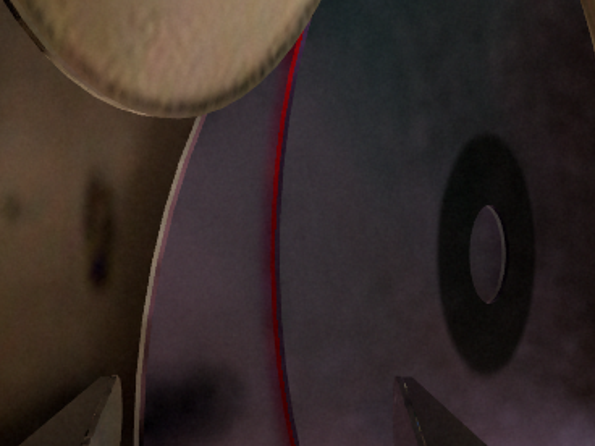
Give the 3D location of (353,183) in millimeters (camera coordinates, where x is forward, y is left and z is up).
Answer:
(170, -7, 5)

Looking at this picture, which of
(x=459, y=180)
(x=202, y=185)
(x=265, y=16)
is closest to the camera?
(x=265, y=16)

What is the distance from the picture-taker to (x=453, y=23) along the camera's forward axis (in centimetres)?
19.6

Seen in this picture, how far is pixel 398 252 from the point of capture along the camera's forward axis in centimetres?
18.0

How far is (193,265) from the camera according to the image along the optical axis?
14.3 centimetres

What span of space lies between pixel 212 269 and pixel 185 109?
0.127ft

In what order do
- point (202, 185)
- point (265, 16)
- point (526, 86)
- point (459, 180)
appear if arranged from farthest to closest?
point (526, 86) > point (459, 180) > point (202, 185) > point (265, 16)

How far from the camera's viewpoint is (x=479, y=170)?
20.3 centimetres

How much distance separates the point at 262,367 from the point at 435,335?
4.2 centimetres

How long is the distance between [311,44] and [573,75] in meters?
0.09

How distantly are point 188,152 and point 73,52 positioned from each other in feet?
0.17

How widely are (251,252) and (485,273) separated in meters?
0.07

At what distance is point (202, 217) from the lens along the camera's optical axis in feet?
0.47

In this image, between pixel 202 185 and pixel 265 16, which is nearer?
pixel 265 16

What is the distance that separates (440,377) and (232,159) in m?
0.06

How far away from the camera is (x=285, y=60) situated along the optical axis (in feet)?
0.52

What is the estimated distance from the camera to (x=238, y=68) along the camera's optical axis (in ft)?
0.39

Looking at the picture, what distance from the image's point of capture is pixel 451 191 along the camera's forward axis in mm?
195

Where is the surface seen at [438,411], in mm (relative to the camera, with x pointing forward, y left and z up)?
(140, -15, -20)

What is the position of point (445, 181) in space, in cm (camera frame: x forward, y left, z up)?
(19.3, -2.1, 0.6)

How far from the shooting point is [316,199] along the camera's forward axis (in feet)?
0.53

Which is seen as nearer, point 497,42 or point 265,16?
point 265,16
